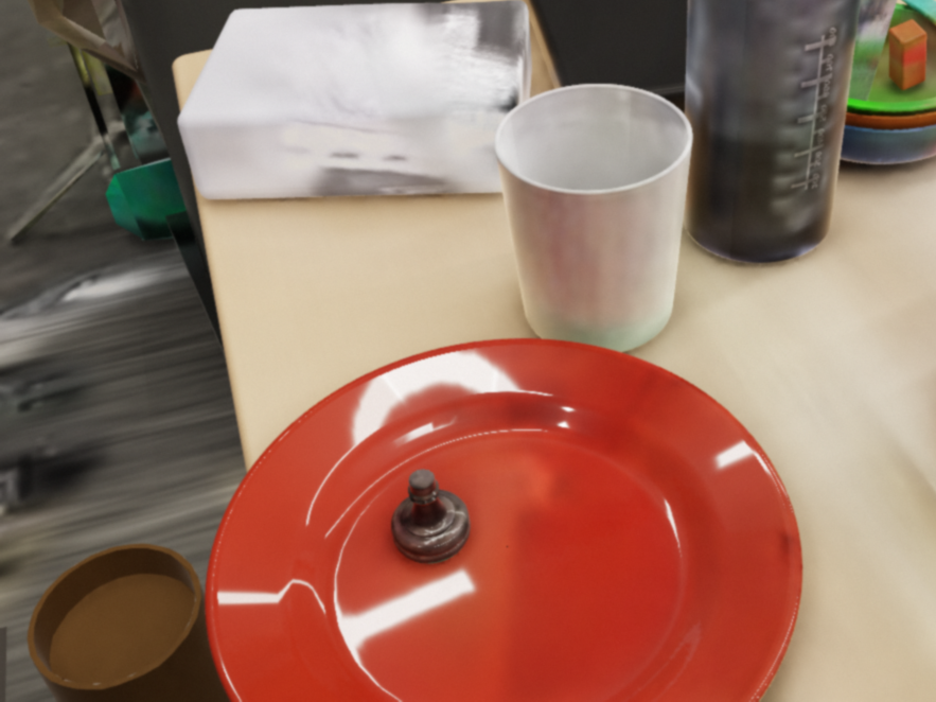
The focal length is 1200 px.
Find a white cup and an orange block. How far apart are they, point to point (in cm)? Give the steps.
White cup: at (617, 293), depth ≈ 61.5 cm
Orange block: at (912, 35), depth ≈ 76.8 cm
Gap across the image ≈ 25.9 cm
Depth gap = 76.8 - 61.5 = 15.3 cm
Straight-line distance = sqrt(gap across the image^2 + depth gap^2) = sqrt(25.9^2 + 15.3^2) = 30.1 cm
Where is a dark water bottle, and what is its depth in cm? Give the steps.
Location: (756, 138)
Edges: (684, 88), (848, 94)
Size in pixels = sqrt((848 - 684)^2 + (94 - 88)^2) = 164 px
Physical size ≈ 8.8 cm
Distance from the camera = focal length * physical size / size in pixels = 1200 * 8.8 / 164 = 64.4 cm
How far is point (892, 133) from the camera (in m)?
0.72
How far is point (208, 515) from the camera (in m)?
1.84
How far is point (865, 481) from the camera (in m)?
0.57
